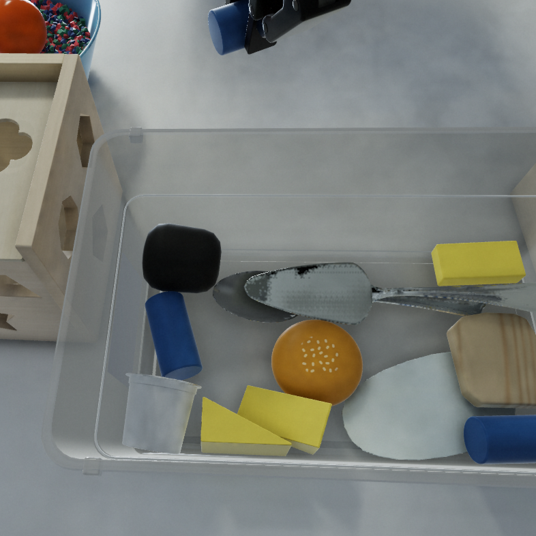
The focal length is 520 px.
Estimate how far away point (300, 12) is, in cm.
25.1
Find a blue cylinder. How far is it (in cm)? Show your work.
Position in the image: (164, 323)
Edges: (153, 340), (192, 331)
Span in the image = sqrt((192 - 153)^2 + (340 - 331)^2) = 40 px
True span ≈ 2.8 cm
Distance from the camera = focal length * true span / span in the image = 520 * 2.8 / 40 = 36.4 cm
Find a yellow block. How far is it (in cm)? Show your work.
Position in the image: (473, 266)
Edges: (477, 242), (479, 284)
Span in the image = sqrt((479 - 477)^2 + (284 - 242)^2) = 42 px
True span ≈ 3.1 cm
Distance from the camera = focal length * true span / span in the image = 520 * 3.1 / 42 = 38.4 cm
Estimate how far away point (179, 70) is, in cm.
51.1
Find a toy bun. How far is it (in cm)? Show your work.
Position in the image: (335, 371)
Edges: (273, 348), (362, 372)
Span in the image = sqrt((362 - 273)^2 + (372 - 348)^2) = 92 px
True span ≈ 6.1 cm
Distance from the camera = focal length * true span / span in the image = 520 * 6.1 / 92 = 34.5 cm
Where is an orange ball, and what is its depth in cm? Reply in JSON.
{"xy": [12, 29], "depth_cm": 42.9}
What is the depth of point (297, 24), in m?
0.26
